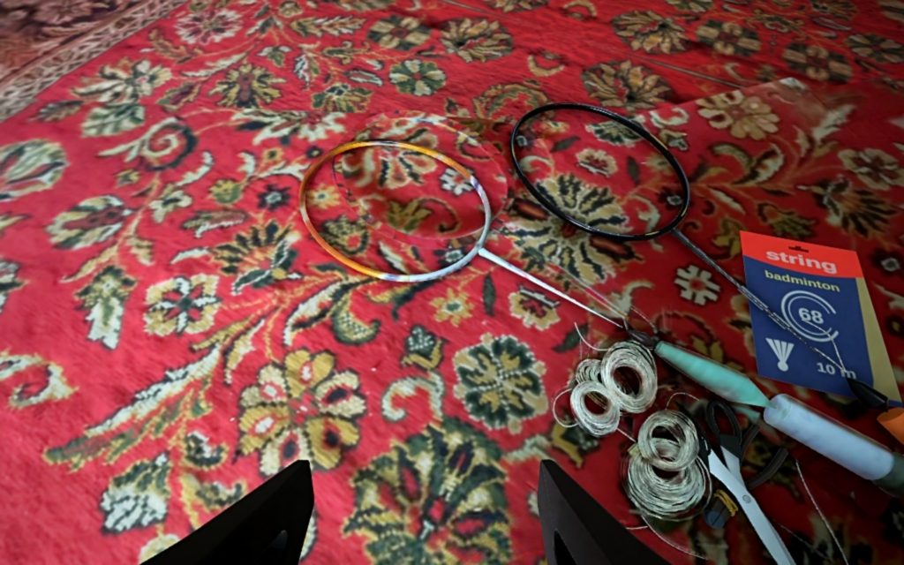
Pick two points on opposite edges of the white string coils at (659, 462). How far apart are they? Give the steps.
Real size ≈ 6.9 cm
Endpoints: (620, 475), (698, 451)
Size in the image = sqrt((698 - 620)^2 + (475 - 451)^2) = 82 px
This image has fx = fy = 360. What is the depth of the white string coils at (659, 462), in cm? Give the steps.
Distance = focal length * real size / size in the image = 360 * 6.9 / 82 = 30.3 cm
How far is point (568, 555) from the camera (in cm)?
7.8
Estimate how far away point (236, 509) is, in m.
0.067
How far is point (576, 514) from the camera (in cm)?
6.6
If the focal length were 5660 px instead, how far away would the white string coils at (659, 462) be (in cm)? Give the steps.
Distance = focal length * real size / size in the image = 5660 * 6.9 / 82 = 476.3 cm
